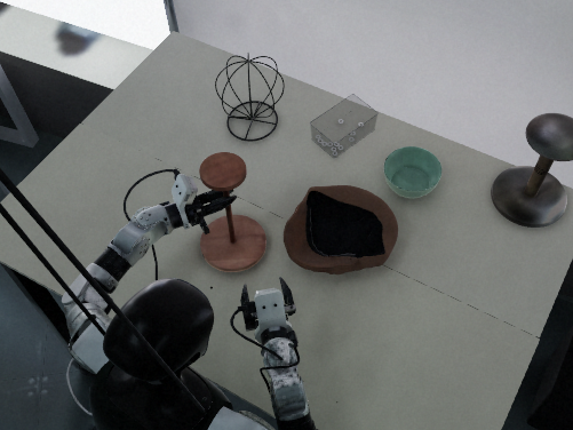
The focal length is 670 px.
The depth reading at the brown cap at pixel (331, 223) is 1.48 m.
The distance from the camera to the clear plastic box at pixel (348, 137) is 1.59 m.
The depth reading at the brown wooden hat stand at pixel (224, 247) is 1.46 m.
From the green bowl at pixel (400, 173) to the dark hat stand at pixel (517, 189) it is 0.27 m.
